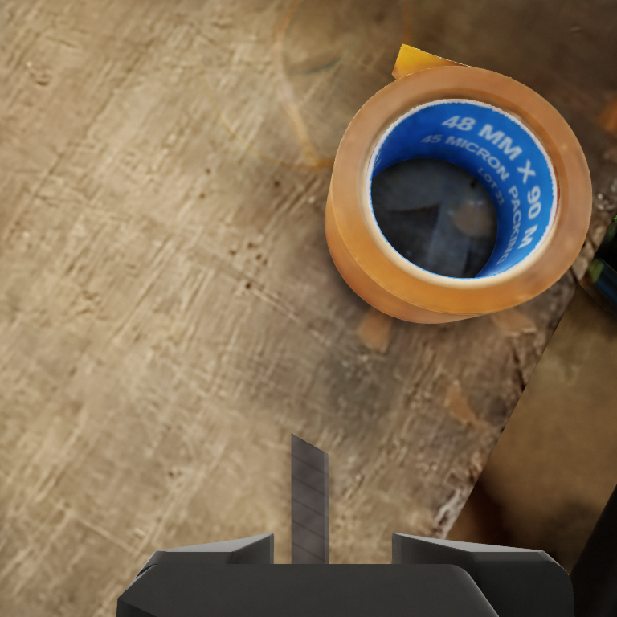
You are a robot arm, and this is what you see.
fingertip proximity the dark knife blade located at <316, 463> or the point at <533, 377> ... dark knife blade located at <316, 463>
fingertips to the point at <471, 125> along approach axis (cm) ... 0.6
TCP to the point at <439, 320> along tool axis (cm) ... 1.7
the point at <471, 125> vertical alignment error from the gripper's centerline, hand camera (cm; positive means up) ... 17.8
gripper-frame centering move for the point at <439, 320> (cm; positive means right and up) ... [5.0, 9.1]
